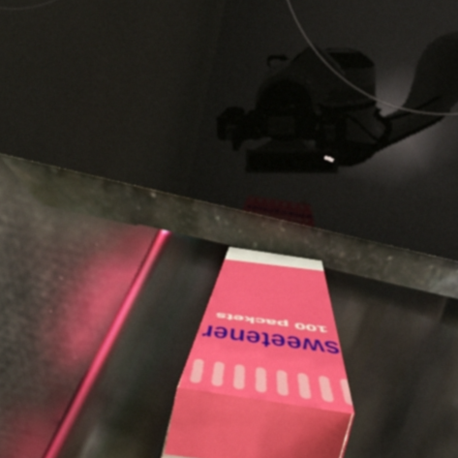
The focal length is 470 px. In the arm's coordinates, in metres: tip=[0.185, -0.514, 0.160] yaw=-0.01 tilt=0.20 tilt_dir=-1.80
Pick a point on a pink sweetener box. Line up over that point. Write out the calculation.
Pink sweetener box: at (237, 394)
Going straight down, the gripper lands at: (270, 184)
Gap right in the picture ≈ -0.007 m
Gap up in the picture ≈ -0.043 m
Picture right, in the arm's axes = (cos(yaw), sin(yaw)) = (cos(-0.01), sin(-0.01)) = (1.000, -0.010)
Picture up, in the arm's axes = (-sin(yaw), cos(yaw)) = (0.010, 1.000)
Move = gap right × picture right + gap up × picture up = -0.007 × (1.000, -0.010) + (-0.043) × (0.010, 1.000) = (-0.007, -0.043) m
Target = tip + move = (0.185, -0.514) + (-0.007, -0.043) = (0.178, -0.557) m
Distance to move = √((-0.007)² + (-0.043)²) = 0.044 m
Lined up already (within 0.02 m)? 0.044 ≥ 0.02, so no
